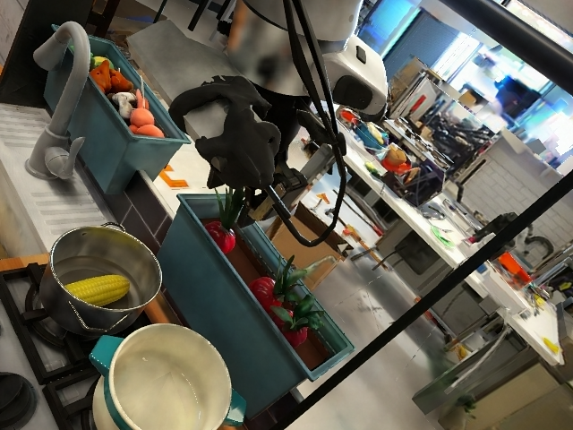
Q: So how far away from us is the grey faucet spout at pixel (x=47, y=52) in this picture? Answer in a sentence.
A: The distance between the lens and the grey faucet spout at pixel (x=47, y=52) is 0.60 meters.
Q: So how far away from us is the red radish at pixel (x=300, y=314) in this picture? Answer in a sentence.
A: Relative to the camera, the red radish at pixel (x=300, y=314) sits at a depth of 0.43 meters.
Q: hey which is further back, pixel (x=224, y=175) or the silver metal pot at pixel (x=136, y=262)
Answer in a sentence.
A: Comparing pixel (x=224, y=175) with the silver metal pot at pixel (x=136, y=262), the object at greater depth is the silver metal pot at pixel (x=136, y=262).
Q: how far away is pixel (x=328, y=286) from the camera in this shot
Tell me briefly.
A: The image puts pixel (x=328, y=286) at a depth of 2.01 meters.
